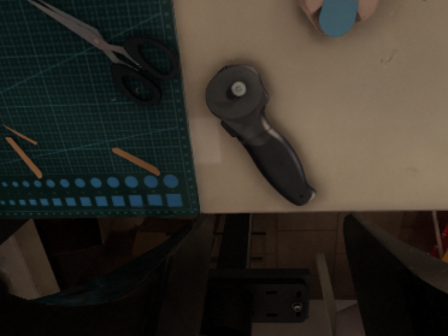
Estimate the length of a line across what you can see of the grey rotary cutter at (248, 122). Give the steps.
Real size ~ 15.0 cm
Opposite edges: (222, 68), (285, 198)
Apparent size = sqrt((285 - 222)**2 + (198 - 68)**2) = 144 px
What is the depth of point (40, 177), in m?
0.377
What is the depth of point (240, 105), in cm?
31.6
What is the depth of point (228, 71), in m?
0.302
